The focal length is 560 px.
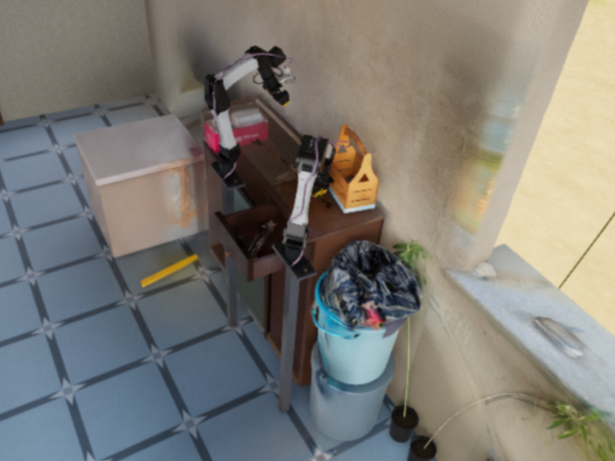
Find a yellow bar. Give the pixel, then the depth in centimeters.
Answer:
[189, 261], 350.5 centimeters

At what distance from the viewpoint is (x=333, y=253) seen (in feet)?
7.647

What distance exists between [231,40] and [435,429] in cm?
243.8

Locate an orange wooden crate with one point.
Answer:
[341,197]

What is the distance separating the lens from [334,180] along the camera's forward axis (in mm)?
2343

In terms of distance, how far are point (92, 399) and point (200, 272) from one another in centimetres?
101.7

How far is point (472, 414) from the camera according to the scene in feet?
7.456

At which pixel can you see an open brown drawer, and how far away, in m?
(242, 258), 2.176 m

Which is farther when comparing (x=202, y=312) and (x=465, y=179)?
(x=202, y=312)

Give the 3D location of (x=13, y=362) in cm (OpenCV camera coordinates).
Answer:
(-153.9, 69.3, 287.0)

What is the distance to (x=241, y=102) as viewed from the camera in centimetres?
303.4

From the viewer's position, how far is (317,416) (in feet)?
8.633

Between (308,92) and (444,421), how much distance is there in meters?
1.657

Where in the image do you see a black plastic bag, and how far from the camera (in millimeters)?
(375,286), 2114 millimeters

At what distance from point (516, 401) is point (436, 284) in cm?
52.1

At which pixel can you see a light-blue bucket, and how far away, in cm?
(344, 349), 223.6 cm

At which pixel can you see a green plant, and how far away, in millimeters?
(400, 423), 2609 millimeters

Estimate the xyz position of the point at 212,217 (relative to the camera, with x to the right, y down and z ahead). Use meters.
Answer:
(-0.587, -0.082, 3.440)

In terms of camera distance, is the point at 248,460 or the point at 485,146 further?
the point at 248,460

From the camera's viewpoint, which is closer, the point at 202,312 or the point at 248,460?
the point at 248,460

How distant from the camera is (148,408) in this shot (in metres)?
2.722

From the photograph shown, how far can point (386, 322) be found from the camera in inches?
82.40

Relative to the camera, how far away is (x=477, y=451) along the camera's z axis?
2310mm
